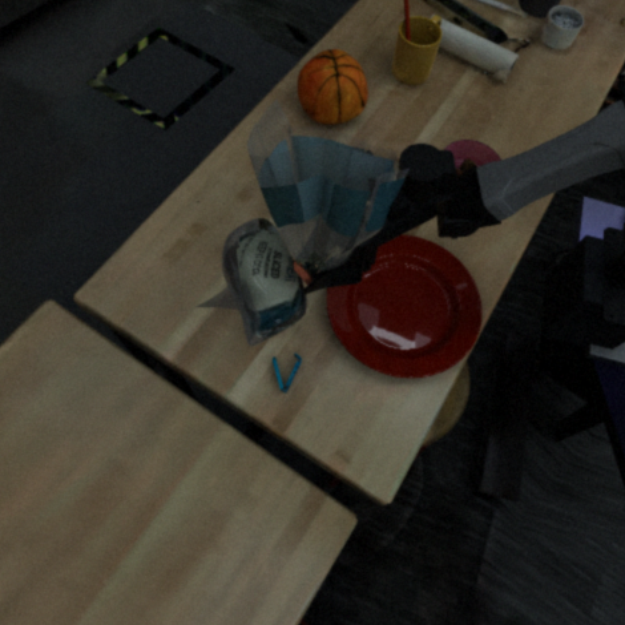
Q: As seen in the photo, which lies farther from the camera: the white container at x=565, y=31 or the red plate at x=427, y=311?
A: the white container
Q: Is it the case that point x=244, y=424 is closer to the camera than point x=529, y=129? Answer yes or no.
A: no
Q: Would you say point x=176, y=91 or the white paper roll at x=491, y=57 is farther from the camera?
A: point x=176, y=91
